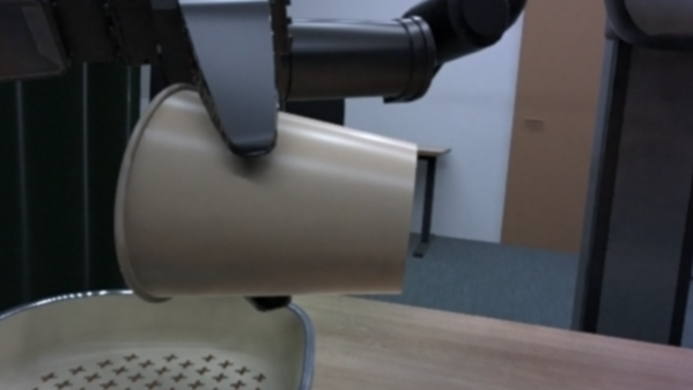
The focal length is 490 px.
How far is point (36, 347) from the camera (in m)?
0.229
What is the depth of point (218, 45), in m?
0.142
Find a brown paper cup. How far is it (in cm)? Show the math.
Pixel: (336, 192)
Edges: (116, 188), (410, 217)
Apparent size = √((410 - 116)² + (217 - 188)²) = 295 px
Actual size ≈ 8.1 cm
Distance from the camera = focal length × actual size / apparent size = 490 × 8.1 / 295 = 13.5 cm
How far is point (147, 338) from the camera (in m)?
0.256
